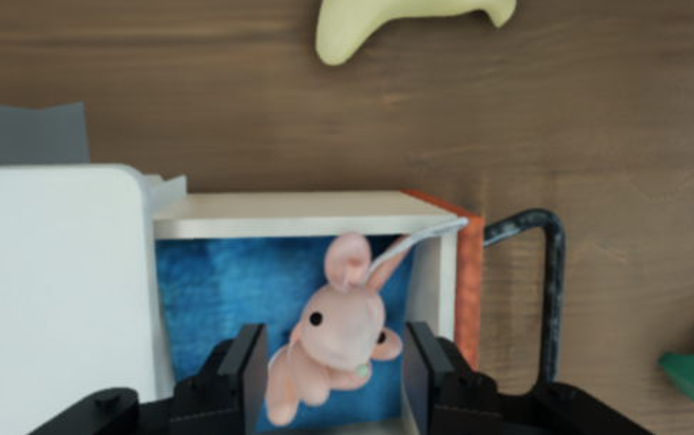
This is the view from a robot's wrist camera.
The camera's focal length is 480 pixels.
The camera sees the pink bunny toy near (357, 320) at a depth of 166 mm.
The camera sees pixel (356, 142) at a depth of 244 mm.
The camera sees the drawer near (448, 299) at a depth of 171 mm.
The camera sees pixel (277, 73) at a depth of 234 mm.
